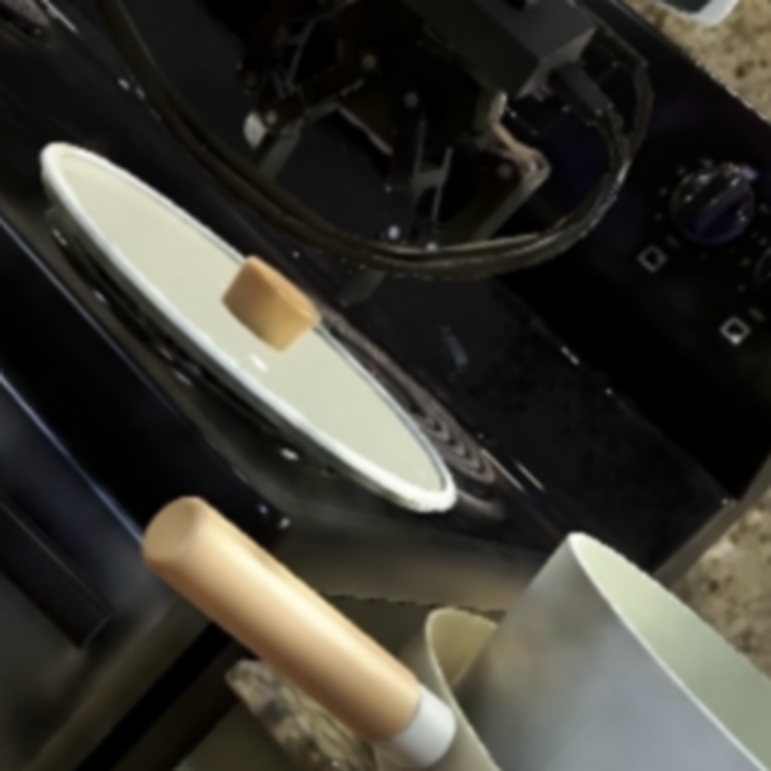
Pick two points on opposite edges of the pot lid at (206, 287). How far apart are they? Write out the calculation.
Real span ~ 24.5 cm
Edge pixels: (48, 147), (450, 505)
Span in pixels = sqrt((450 - 48)**2 + (505 - 147)**2) = 538 px
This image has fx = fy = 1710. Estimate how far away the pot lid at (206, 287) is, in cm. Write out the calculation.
Depth = focal length * real span / span in pixels = 1710 * 24.5 / 538 = 77.9 cm
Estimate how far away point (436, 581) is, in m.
0.792
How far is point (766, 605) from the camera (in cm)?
117.7
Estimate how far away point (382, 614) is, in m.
0.781
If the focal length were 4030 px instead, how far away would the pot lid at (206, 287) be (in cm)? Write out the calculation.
Depth = focal length * real span / span in pixels = 4030 * 24.5 / 538 = 183.5 cm
